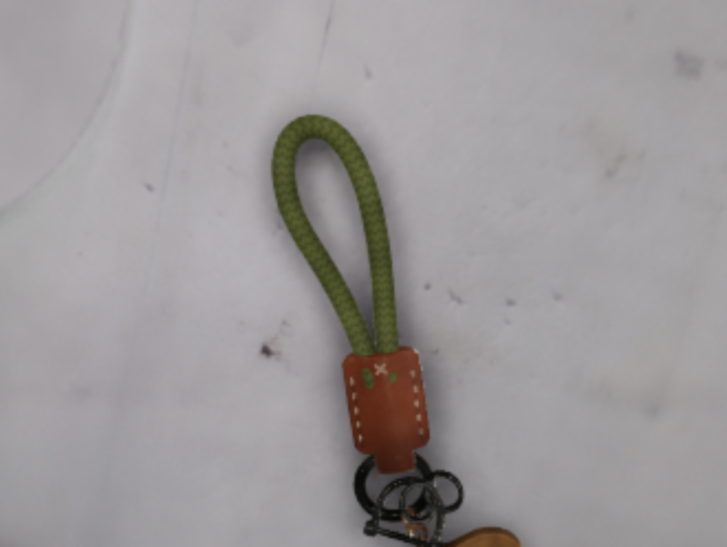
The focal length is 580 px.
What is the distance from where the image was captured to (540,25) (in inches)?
6.22

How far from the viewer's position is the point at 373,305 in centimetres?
16.5

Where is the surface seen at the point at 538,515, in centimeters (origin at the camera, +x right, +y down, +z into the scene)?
(5.5, 7.5, 17.5)

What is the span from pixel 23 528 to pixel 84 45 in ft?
0.48

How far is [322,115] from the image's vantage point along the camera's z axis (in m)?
0.16

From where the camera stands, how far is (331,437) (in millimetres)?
177

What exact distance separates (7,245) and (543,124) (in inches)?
6.21

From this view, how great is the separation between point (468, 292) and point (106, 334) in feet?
0.35

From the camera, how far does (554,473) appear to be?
173 millimetres

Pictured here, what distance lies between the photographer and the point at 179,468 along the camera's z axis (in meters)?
0.18

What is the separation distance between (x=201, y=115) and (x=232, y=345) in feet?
0.22

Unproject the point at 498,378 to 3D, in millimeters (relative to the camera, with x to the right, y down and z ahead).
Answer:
(41, 32, 171)

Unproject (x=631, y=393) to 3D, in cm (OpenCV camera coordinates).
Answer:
(8.1, 3.6, 16.8)

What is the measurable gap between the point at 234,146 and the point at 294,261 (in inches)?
1.42

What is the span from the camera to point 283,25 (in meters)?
0.16

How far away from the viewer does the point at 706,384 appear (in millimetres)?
166

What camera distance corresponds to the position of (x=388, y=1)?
0.526 ft

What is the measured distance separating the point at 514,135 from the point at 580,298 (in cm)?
5.1
